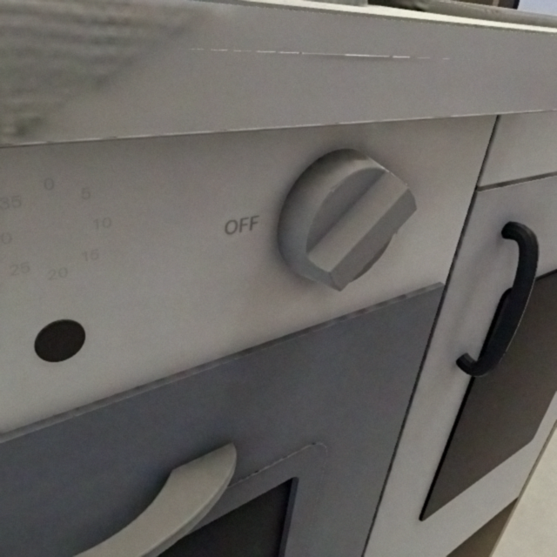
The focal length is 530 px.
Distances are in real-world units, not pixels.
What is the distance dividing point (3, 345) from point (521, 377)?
13.80 inches

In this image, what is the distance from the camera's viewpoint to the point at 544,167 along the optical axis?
10.23 inches

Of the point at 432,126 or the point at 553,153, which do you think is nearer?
the point at 432,126

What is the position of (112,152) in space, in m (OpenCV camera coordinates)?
(-0.039, -0.030, 0.125)

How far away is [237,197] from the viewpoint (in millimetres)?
153

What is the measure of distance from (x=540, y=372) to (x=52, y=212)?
0.384 m

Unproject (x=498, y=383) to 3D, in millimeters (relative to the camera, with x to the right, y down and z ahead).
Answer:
(146, 70, 355)

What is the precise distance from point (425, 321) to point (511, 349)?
12.3cm

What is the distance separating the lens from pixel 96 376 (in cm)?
15.2

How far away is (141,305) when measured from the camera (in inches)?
5.92

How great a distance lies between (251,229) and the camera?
16.3cm

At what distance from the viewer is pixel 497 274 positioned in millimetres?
283

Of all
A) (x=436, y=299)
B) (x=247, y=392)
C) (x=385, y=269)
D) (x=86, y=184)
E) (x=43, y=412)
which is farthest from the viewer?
(x=436, y=299)

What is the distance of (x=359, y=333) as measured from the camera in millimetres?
220

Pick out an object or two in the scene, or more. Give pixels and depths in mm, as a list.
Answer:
- oven knob [340, 242]: 164 mm

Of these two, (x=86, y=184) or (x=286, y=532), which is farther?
(x=286, y=532)

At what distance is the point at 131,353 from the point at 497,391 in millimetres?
286

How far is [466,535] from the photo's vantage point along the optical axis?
0.503m
